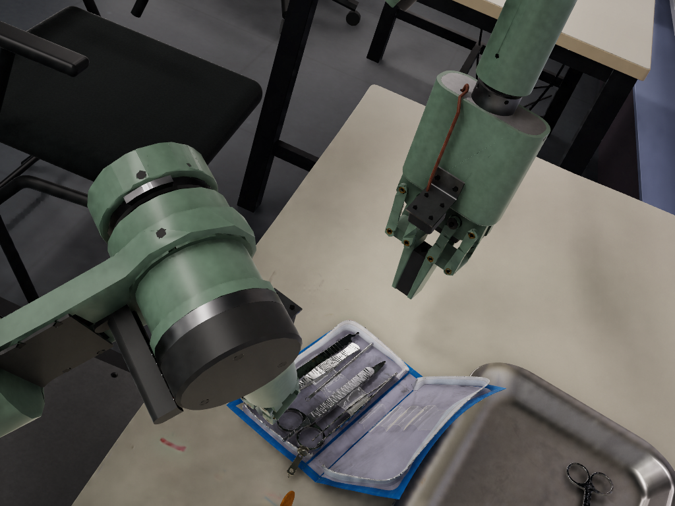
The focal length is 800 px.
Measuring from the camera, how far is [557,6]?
559 millimetres

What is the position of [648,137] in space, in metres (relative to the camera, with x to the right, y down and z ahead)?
(0.966, -0.359, 2.476)

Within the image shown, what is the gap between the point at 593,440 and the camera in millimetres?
743

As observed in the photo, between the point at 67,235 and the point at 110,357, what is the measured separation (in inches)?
19.64

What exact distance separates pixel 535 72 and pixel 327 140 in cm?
188.7

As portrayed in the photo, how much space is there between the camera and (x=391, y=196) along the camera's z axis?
38.13 inches

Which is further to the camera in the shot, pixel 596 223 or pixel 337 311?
pixel 596 223

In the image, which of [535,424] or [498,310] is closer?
[535,424]

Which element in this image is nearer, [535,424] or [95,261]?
[535,424]

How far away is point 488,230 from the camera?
691mm

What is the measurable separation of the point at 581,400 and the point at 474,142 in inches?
12.32

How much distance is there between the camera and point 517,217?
39.96 inches

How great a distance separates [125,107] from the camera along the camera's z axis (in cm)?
141.3

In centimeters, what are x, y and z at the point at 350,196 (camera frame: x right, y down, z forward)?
(1.5, -6.8, 94.5)

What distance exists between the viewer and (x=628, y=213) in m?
1.102

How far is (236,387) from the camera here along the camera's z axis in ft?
1.086

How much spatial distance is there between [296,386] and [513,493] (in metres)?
0.237
